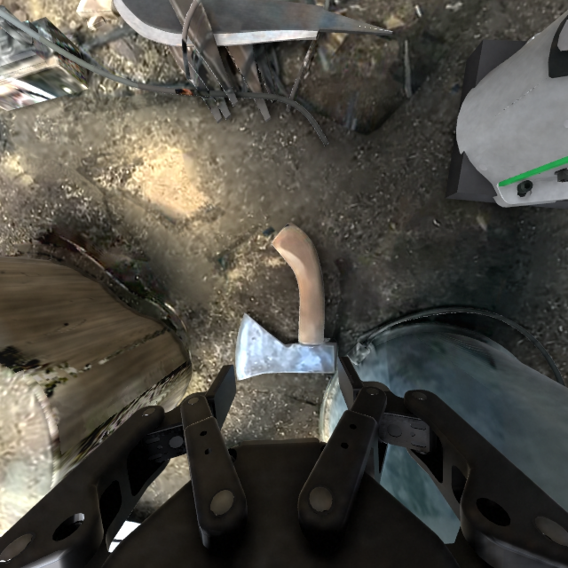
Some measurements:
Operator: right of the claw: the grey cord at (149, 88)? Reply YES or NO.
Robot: NO
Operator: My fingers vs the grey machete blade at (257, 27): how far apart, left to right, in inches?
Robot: 1.5in to the left
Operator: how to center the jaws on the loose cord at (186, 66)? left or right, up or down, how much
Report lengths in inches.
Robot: 4.8in to the left and 12.1in up
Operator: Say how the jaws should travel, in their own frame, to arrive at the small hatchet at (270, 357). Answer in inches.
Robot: 1.0in to the left, 2.1in down and 5.1in forward
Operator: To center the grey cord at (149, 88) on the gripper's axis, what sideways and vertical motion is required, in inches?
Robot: 6.9in to the left and 11.5in up
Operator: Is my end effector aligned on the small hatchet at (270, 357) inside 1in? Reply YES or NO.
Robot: NO
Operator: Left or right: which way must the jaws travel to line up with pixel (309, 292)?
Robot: Right
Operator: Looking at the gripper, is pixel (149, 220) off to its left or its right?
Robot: Left
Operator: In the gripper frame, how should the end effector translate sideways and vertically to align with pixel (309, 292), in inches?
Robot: 1.0in to the right and 1.5in up
